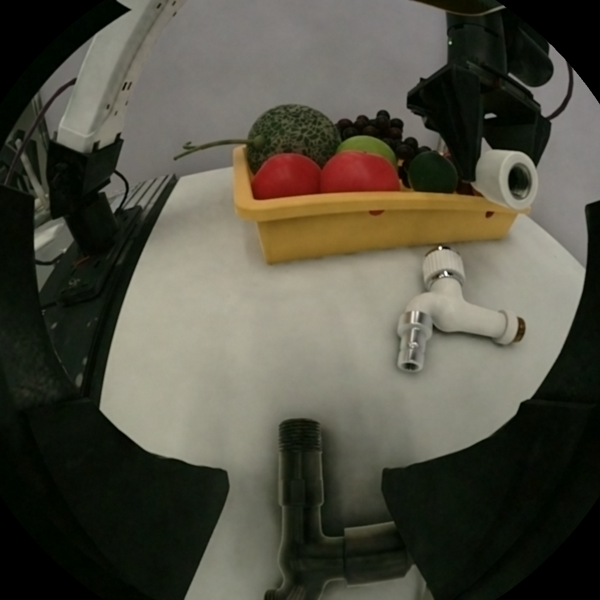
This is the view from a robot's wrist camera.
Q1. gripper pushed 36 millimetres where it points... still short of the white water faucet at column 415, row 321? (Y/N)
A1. Y

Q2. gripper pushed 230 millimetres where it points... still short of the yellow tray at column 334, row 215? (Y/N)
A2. N

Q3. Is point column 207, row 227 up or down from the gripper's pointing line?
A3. up

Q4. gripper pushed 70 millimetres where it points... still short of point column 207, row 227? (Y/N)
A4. Y

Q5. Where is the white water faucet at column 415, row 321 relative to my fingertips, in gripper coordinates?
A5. right by 68 millimetres, up by 56 millimetres, forward by 57 millimetres

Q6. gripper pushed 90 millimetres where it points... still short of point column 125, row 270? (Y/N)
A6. Y

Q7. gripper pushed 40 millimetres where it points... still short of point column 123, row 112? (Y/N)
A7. Y

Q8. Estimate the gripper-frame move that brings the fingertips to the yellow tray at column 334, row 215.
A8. right by 25 millimetres, up by 136 millimetres, forward by 104 millimetres

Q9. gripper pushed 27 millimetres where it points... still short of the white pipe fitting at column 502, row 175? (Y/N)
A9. N

